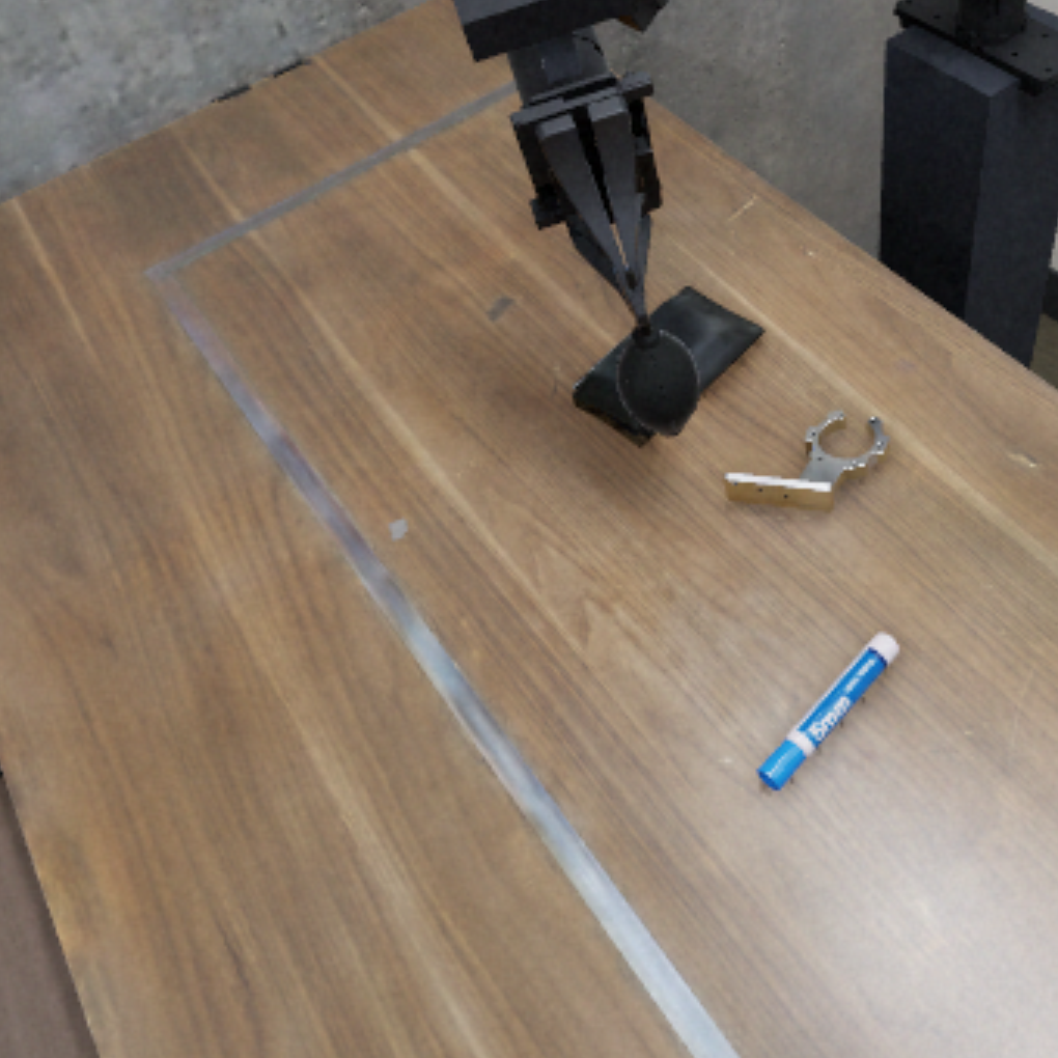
Could you tell me the width of the black air blower at (673, 393)?
A) 3.8 centimetres
B) 8.4 centimetres
C) 5.7 centimetres
D) 2.6 centimetres
-> C) 5.7 centimetres
So how far away from us is the black air blower at (673, 393) in this picture?
A) 67.7 centimetres
B) 107.0 centimetres
-> A) 67.7 centimetres
